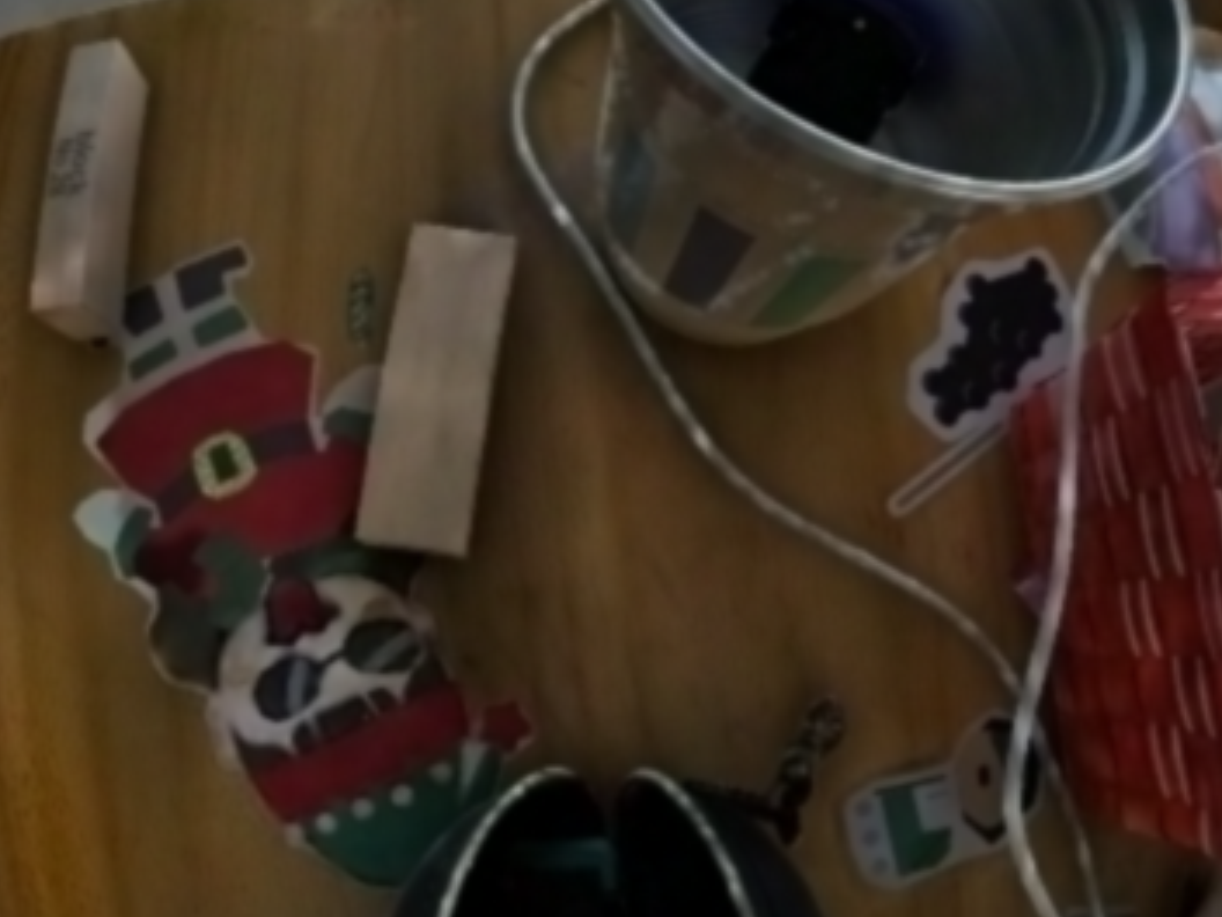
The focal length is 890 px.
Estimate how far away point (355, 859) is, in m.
0.194
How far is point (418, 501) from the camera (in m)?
0.190
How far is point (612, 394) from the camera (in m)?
0.214
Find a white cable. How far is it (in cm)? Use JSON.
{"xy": [1025, 720], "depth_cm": 13.4}
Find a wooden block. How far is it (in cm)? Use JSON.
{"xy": [446, 428], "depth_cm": 19.2}
